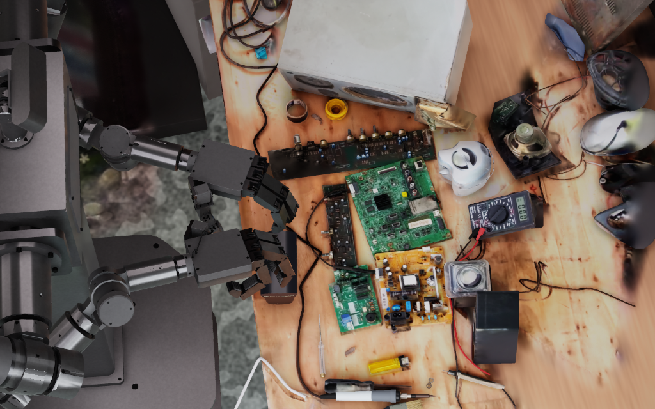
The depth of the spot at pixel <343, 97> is 4.6 m.
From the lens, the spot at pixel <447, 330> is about 4.4 m away.
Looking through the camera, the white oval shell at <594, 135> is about 4.5 m away.
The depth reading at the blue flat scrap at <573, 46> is 4.6 m.
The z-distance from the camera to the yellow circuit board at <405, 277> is 4.4 m.
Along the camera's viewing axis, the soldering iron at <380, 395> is 4.3 m out.
